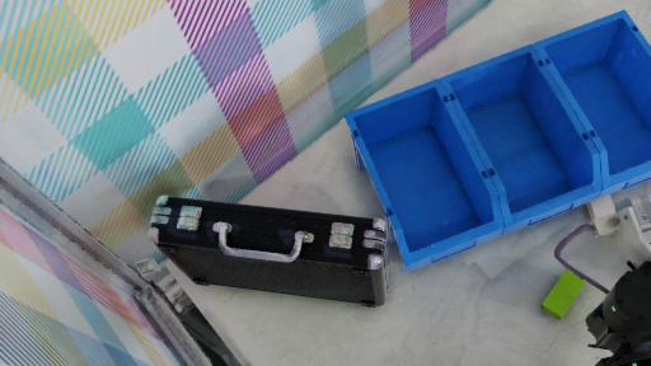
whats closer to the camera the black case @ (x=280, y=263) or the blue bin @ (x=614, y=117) black case
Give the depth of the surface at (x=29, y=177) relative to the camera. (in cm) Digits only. 79.7
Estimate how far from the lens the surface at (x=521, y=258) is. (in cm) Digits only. 102.7
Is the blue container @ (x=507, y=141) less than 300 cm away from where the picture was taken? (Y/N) Y
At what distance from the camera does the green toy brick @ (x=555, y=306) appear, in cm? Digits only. 96.9
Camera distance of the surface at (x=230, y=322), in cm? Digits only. 103.6
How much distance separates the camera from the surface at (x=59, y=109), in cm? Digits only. 75.3
